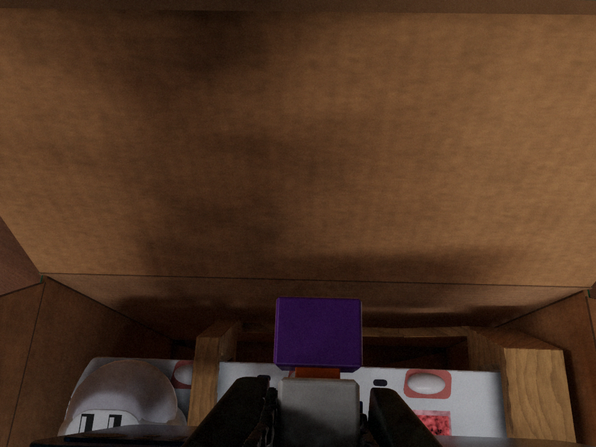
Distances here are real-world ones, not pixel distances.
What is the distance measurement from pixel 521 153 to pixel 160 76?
4.46 inches

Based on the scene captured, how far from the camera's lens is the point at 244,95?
0.136 meters

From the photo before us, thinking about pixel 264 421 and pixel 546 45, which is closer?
pixel 264 421

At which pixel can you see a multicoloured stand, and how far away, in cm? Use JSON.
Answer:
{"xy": [313, 343], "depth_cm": 10.4}

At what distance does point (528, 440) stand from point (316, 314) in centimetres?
10.6

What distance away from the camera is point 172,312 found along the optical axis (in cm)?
28.5

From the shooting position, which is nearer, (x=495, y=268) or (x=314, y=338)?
(x=314, y=338)

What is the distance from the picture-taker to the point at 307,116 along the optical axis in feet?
0.460

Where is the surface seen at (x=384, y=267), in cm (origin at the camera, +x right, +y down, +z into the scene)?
(3.6, 1.8, 19.5)

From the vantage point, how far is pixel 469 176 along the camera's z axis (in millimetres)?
156

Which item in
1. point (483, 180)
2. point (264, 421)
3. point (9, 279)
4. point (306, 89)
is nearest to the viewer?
point (264, 421)

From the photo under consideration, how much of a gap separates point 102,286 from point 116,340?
77 mm

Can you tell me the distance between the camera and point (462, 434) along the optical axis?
0.684 ft

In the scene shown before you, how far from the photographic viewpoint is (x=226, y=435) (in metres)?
0.067

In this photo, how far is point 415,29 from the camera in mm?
120

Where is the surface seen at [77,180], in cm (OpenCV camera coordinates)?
(-7.8, -1.5, 16.3)

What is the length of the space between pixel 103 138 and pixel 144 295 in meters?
0.114

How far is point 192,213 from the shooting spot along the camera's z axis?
174 millimetres
